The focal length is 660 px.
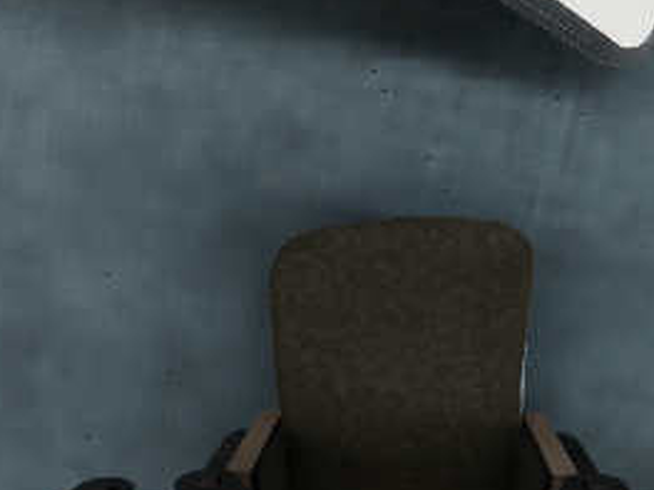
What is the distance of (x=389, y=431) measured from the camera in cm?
14.0

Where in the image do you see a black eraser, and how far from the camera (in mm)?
[369,302], 135 mm

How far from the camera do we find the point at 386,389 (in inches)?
5.47

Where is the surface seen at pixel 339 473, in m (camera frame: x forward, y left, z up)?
(0.143, -0.002, -0.051)

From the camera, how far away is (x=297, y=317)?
0.139 m

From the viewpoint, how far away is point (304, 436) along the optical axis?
0.468 ft

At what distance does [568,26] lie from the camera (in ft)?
0.354

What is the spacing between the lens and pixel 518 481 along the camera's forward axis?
0.449 ft

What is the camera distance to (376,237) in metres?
0.133

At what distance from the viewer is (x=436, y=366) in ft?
0.448
